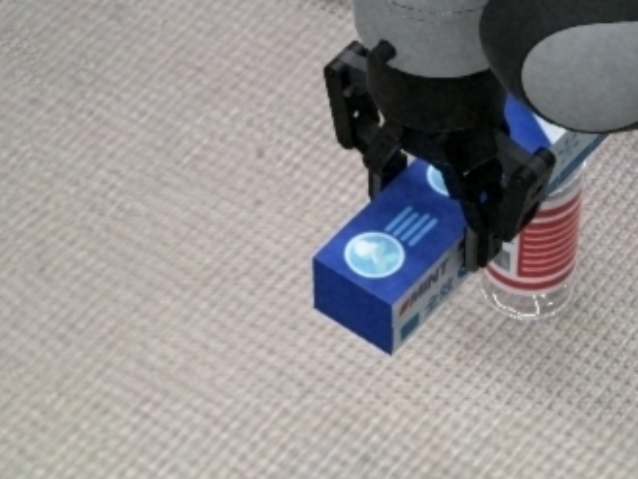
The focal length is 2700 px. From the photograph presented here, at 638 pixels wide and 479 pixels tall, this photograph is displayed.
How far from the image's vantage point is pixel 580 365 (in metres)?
1.792

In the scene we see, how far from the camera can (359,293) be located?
4.731 ft

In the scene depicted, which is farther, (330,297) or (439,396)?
(439,396)

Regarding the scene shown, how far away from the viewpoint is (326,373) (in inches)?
70.42

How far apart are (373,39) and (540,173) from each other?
12.0 cm

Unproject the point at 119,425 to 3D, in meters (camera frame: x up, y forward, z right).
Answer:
(-0.122, 1.763, -0.130)

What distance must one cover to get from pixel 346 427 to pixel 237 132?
0.895 ft

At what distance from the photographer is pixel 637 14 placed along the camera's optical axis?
1.172 metres

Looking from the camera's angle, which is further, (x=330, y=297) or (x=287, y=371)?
(x=287, y=371)

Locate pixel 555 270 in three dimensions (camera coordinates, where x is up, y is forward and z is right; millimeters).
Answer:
(-20, 1776, 155)

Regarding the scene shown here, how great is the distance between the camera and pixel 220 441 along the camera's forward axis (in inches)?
69.05

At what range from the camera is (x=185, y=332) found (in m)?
1.813

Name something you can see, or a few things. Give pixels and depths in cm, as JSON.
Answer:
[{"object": "blue white box", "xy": [394, 282], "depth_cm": 143.8}]

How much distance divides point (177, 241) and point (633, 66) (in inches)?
28.48

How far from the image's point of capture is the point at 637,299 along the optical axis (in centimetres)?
182.7

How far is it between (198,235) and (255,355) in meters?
0.113

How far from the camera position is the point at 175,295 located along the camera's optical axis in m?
1.834

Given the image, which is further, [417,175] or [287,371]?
[287,371]
